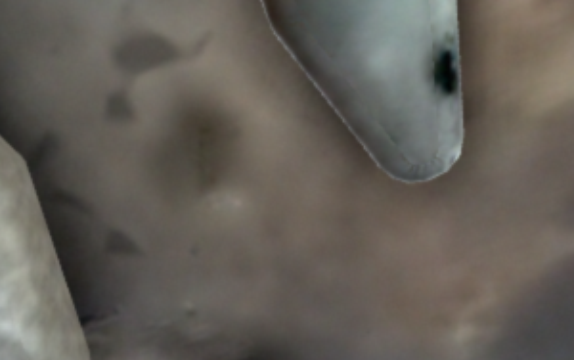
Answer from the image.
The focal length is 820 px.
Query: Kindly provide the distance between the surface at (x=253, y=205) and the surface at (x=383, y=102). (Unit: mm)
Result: 25 mm
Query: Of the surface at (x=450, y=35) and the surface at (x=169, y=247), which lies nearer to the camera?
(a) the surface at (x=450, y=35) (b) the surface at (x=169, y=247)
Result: (a)
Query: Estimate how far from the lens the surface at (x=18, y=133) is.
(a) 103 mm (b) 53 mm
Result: (a)
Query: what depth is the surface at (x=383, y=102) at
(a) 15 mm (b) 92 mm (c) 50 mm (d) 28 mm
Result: (b)
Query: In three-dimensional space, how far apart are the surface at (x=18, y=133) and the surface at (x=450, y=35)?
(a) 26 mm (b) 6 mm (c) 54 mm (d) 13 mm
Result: (c)
